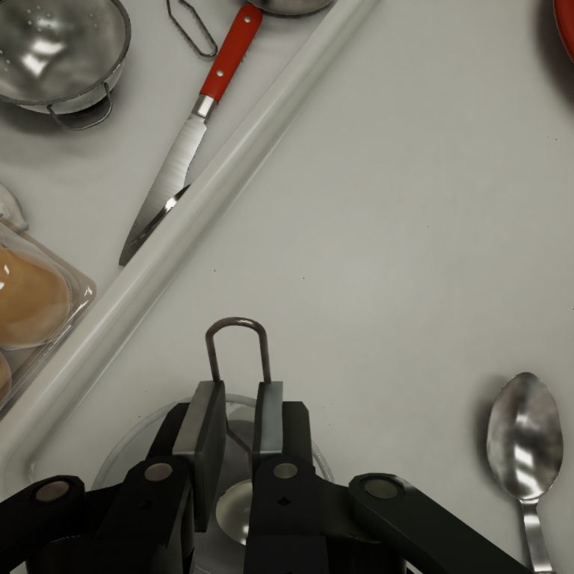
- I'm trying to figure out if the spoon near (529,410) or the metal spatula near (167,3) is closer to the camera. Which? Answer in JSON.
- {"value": "spoon"}
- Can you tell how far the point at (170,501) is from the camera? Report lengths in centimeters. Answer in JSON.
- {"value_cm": 8.6}
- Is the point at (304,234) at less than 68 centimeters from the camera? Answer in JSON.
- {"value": true}
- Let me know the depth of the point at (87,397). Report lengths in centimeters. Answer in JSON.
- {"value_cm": 24.9}
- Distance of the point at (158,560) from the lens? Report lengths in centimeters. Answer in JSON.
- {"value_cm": 7.1}
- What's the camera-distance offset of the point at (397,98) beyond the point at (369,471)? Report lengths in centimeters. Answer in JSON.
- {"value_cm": 8.0}
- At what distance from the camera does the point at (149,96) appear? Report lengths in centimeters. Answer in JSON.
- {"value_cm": 32.2}
